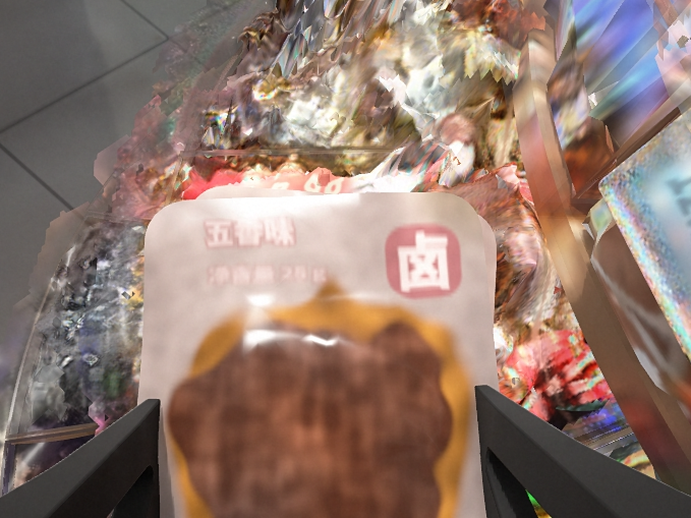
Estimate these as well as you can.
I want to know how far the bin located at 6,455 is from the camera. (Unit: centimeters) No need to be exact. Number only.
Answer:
48
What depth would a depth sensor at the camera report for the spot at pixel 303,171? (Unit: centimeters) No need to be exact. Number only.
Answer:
34
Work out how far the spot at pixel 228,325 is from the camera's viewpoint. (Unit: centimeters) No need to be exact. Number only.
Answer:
11
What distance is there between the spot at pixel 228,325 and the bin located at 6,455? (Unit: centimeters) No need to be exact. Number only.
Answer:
50
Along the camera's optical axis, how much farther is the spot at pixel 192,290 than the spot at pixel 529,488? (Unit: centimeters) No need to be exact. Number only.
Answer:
3
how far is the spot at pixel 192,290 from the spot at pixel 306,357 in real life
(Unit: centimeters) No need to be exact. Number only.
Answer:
3
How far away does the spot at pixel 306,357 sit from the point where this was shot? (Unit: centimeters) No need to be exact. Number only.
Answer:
11
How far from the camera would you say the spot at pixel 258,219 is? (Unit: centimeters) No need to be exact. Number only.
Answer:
12
